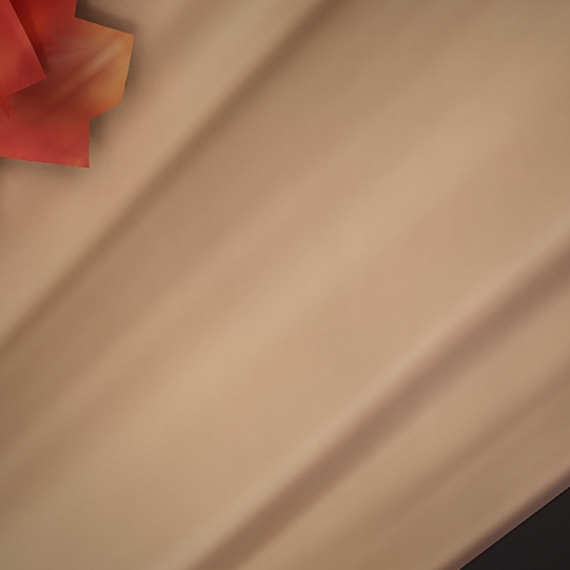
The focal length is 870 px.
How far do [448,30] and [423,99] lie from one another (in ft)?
0.064

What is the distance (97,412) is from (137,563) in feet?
0.179

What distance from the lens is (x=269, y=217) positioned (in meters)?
0.255

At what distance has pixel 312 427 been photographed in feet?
0.882

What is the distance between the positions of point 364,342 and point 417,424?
1.19 inches

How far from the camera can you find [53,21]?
0.242 m

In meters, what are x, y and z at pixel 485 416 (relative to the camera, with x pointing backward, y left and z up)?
(-0.257, -0.060, -0.040)

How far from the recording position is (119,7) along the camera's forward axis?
24.9 cm

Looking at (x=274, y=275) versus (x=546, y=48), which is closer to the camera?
(x=546, y=48)

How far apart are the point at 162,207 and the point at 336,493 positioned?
0.342 ft

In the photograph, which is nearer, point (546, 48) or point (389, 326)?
point (546, 48)

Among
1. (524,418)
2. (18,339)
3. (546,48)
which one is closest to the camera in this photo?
(546,48)

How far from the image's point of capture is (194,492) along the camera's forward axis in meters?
0.282

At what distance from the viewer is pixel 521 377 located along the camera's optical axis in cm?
25.2

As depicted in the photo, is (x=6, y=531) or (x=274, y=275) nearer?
(x=274, y=275)

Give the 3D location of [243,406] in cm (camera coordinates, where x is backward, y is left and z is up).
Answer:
(-27.2, 1.3, -3.8)

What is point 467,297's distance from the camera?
0.249m

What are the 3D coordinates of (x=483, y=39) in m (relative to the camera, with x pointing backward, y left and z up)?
(-0.232, -0.053, 0.066)

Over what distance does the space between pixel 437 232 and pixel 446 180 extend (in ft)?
0.049

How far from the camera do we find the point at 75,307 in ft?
0.901

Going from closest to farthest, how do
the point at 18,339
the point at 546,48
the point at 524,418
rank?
the point at 546,48
the point at 524,418
the point at 18,339

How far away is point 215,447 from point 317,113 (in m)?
0.110

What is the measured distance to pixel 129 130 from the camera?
0.257 meters
